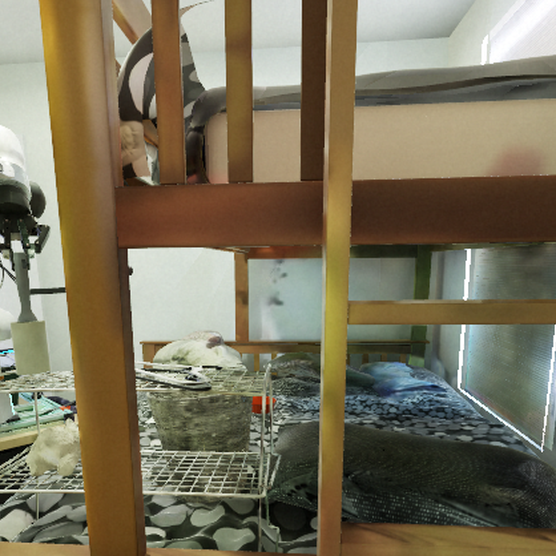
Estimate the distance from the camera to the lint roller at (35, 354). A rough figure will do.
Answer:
About 89 cm.
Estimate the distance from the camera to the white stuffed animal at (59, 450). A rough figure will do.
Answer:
About 88 cm.
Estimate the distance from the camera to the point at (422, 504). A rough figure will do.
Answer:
About 95 cm.
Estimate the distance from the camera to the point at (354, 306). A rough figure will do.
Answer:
About 54 cm.
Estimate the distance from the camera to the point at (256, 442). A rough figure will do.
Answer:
About 152 cm.
